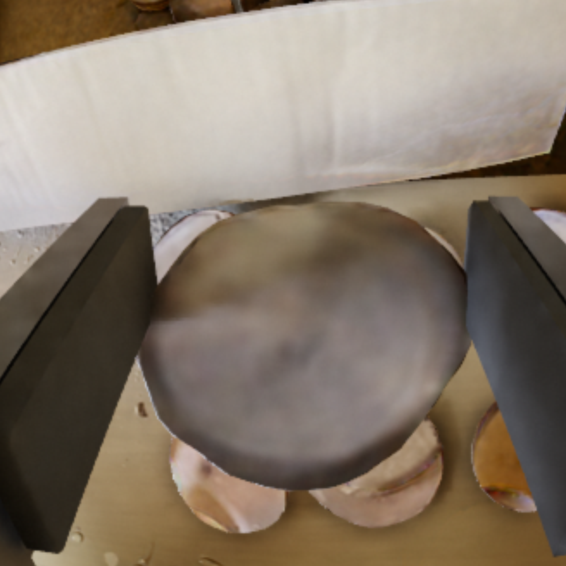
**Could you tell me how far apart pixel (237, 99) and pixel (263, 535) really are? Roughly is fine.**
22 cm.

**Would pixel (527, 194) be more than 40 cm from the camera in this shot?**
No.

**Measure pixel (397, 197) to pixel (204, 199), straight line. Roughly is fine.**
9 cm.

